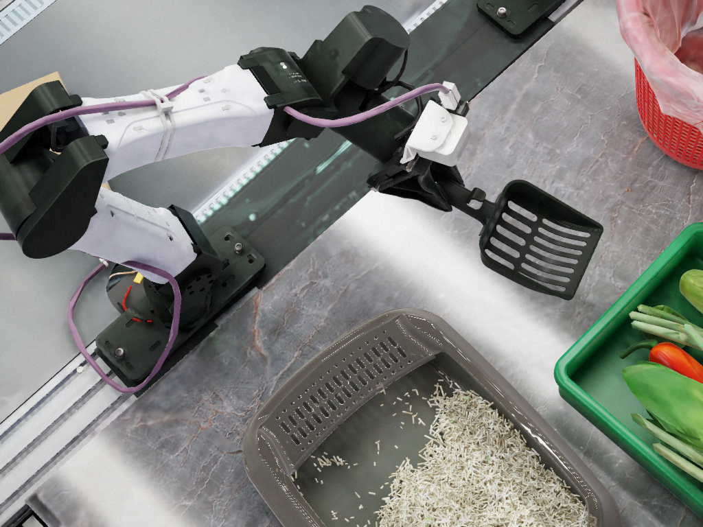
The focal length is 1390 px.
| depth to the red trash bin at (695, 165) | 5 ft |
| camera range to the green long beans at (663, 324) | 5 ft |
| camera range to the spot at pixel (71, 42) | 6 ft |
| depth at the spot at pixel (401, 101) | 4 ft |
